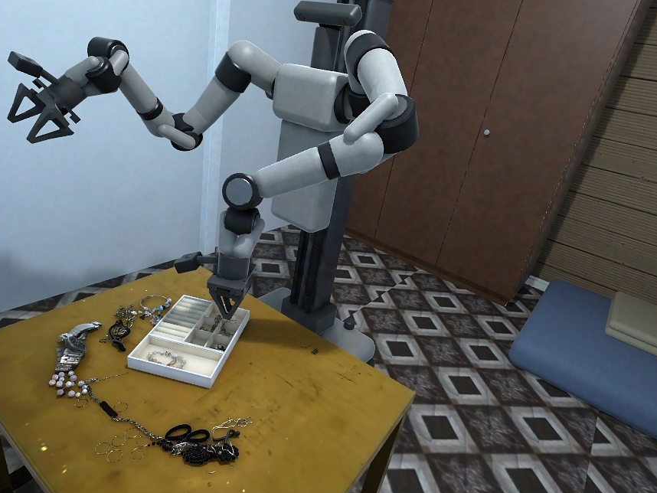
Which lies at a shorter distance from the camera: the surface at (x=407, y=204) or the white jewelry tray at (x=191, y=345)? The white jewelry tray at (x=191, y=345).
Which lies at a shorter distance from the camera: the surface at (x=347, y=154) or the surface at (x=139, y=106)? The surface at (x=347, y=154).
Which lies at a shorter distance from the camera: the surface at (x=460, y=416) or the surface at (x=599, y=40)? The surface at (x=460, y=416).
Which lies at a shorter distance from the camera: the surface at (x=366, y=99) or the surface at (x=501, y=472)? The surface at (x=366, y=99).
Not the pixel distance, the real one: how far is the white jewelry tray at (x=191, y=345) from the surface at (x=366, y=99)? 24.8 in.
